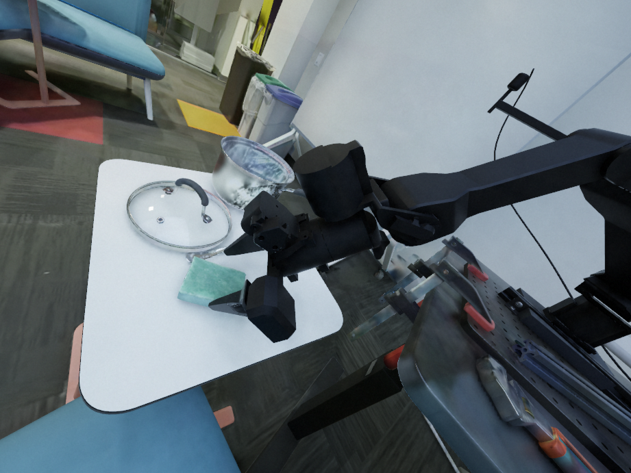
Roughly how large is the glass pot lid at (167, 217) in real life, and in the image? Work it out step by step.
Real size: about 16.0 cm
Edges: (129, 222), (228, 210)
Apparent size = sqrt((228 - 129)^2 + (222 - 210)^2) = 100 px
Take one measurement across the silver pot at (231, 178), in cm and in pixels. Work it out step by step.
Real size: about 18.7 cm
Edges: (211, 178), (287, 162)
Apparent size = sqrt((287 - 211)^2 + (178 - 162)^2) = 78 px
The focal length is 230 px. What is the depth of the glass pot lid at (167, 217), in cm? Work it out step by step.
Depth = focal length * real size / apparent size = 230 * 16.0 / 100 = 36.8 cm
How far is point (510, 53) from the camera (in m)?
1.034
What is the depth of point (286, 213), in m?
0.265
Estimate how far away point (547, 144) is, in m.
0.233
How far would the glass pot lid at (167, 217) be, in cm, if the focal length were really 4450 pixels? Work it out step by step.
Depth = focal length * real size / apparent size = 4450 * 16.0 / 100 = 712.0 cm
